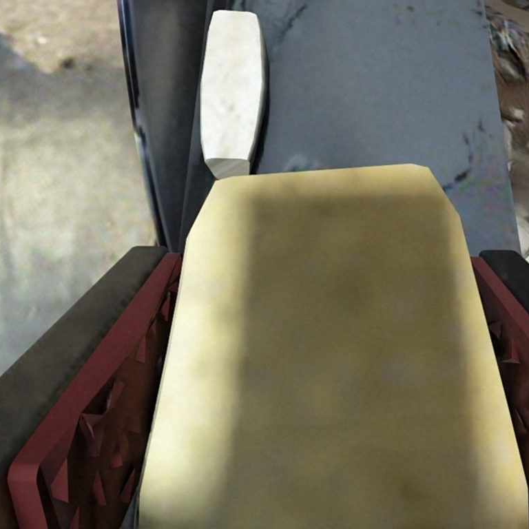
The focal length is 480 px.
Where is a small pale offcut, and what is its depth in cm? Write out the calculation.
Position in the image: (230, 52)
Edges: (200, 93), (266, 97)
Apparent size = √((266 − 200)² + (97 − 93)²) = 66 px
Actual size ≈ 2.4 cm
Depth = focal length × actual size / apparent size = 480 × 2.4 / 66 = 17.5 cm
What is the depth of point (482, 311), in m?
0.051
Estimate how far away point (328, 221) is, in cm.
5.6
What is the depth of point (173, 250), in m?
0.171
